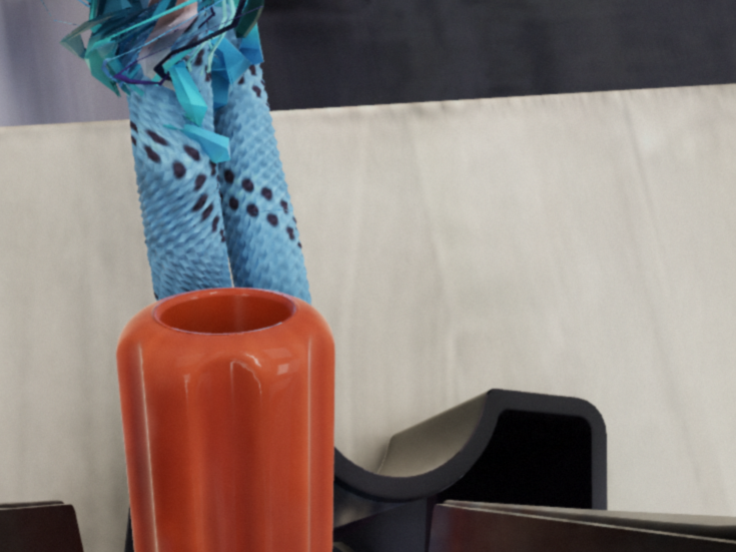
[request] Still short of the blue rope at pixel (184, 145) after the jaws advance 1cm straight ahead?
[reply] Yes.
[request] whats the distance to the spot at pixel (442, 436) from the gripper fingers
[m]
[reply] Around 0.072m.
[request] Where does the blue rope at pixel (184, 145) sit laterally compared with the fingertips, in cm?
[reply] Left 1.0cm.
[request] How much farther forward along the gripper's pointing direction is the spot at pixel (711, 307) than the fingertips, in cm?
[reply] Around 14.3cm.
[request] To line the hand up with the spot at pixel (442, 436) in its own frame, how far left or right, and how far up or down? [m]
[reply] Right 0.036m; down 0.028m.
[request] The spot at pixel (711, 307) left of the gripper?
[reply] No.
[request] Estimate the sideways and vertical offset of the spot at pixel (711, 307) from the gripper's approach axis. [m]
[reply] Right 0.143m; down 0.042m.
